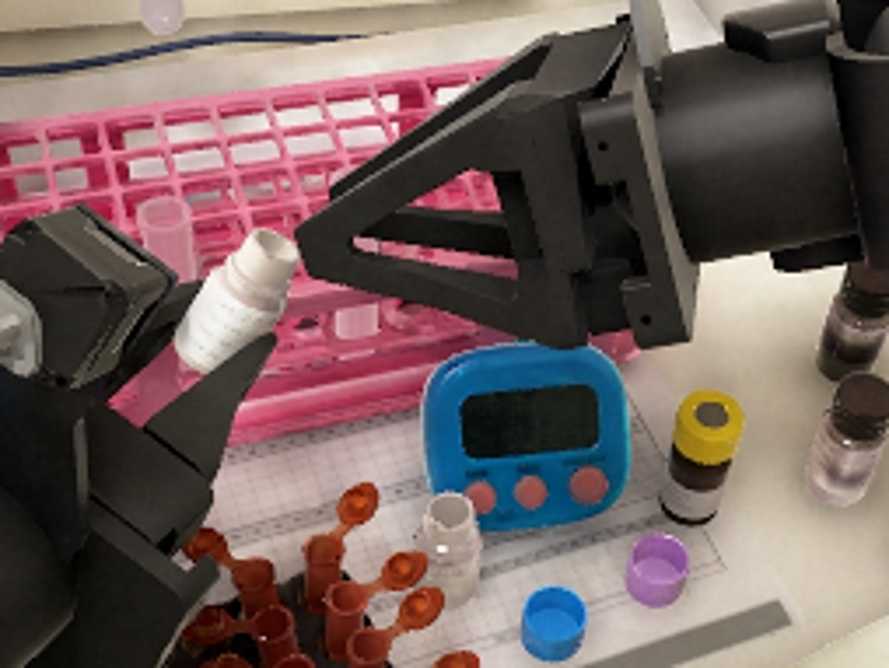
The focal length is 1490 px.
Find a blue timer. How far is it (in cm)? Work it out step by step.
Pixel: (544, 466)
Edges: (424, 435), (629, 435)
Span in the image = 629 − 424 = 205 px
True span ≈ 7.1 cm
Depth = focal length × true span ÷ span in the image = 1490 × 7.1 ÷ 205 = 51.6 cm
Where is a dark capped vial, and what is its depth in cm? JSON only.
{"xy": [841, 330], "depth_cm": 56.9}
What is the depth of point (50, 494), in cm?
31.9
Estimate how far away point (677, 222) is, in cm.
37.6
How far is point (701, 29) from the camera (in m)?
0.718
